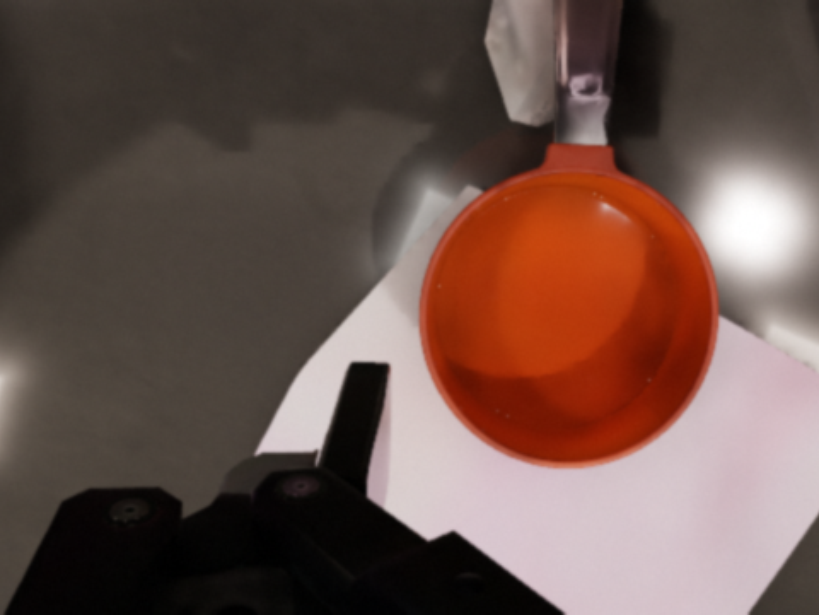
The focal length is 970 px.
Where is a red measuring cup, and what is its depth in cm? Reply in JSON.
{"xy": [586, 291], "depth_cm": 26.5}
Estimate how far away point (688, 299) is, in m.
0.25
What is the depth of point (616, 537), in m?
0.30
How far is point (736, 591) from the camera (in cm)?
30.7
